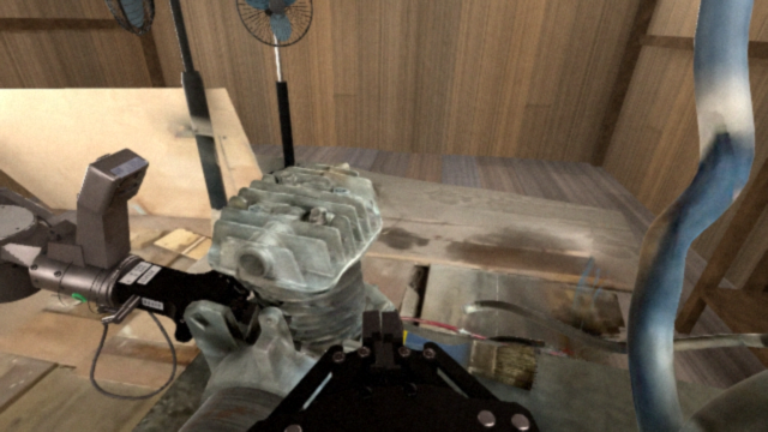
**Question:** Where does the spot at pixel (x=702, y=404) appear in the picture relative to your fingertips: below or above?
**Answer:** Below

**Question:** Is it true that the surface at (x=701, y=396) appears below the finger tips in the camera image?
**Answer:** Yes

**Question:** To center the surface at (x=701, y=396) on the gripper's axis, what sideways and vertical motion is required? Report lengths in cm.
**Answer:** 36.6cm right and 22.9cm down

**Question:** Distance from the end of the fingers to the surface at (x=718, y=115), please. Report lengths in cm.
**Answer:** 20.1cm

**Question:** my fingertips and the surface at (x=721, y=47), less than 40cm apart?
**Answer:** Yes

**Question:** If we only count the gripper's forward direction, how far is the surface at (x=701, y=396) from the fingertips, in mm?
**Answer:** 119mm

